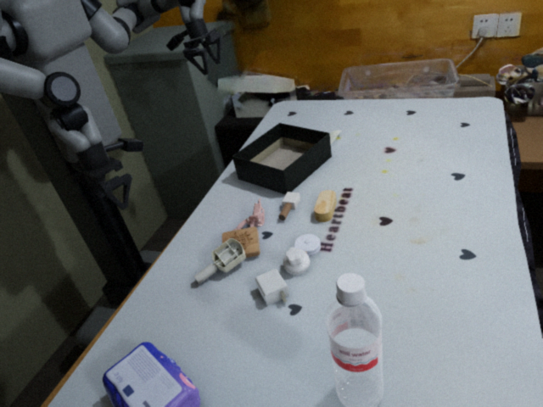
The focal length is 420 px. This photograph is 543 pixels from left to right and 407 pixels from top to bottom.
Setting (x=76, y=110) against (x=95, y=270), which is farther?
(x=95, y=270)

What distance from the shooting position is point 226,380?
0.634 m

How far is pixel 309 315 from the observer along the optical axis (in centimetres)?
70.4

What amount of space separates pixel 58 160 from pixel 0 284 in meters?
0.576

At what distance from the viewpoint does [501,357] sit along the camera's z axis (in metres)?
0.590

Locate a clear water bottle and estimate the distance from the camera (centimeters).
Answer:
[366, 382], 51.4 centimeters

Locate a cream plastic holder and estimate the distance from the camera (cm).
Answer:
(226, 250), 82.0 cm

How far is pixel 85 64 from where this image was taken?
3.580ft

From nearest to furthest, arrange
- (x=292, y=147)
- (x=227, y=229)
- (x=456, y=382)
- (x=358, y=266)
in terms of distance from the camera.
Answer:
(x=456, y=382) → (x=358, y=266) → (x=227, y=229) → (x=292, y=147)

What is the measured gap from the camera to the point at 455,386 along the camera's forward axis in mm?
569

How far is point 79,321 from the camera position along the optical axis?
1.796 metres

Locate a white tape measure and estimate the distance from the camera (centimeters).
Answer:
[306,242], 82.4 centimeters

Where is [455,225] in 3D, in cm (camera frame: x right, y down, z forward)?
(35.6, 4.2, 81.9)

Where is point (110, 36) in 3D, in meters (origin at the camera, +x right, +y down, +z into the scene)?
(-0.429, -0.445, 1.130)

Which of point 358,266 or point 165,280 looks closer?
point 358,266

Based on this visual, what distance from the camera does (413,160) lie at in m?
1.023

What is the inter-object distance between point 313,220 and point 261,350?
12.89 inches

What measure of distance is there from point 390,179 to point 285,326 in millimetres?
458

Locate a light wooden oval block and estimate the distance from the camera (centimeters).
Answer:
[329, 197], 92.0 centimeters

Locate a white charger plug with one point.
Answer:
(265, 282)

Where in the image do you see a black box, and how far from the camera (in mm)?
(271, 161), 1132 mm

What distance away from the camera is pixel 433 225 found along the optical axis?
2.716ft
